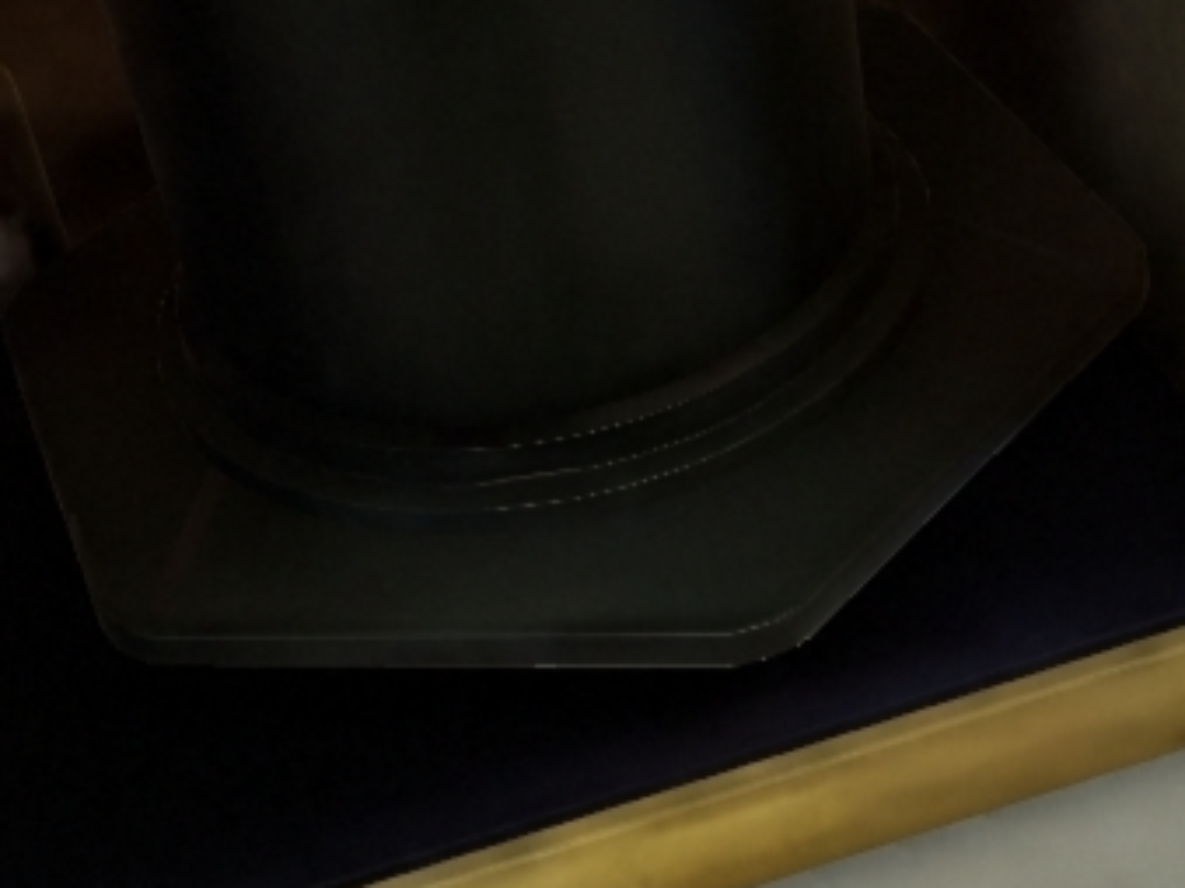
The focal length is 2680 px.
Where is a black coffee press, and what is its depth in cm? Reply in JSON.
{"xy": [561, 358], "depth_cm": 21.9}
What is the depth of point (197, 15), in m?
0.205
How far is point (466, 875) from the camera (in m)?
0.230
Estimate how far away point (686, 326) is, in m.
0.220
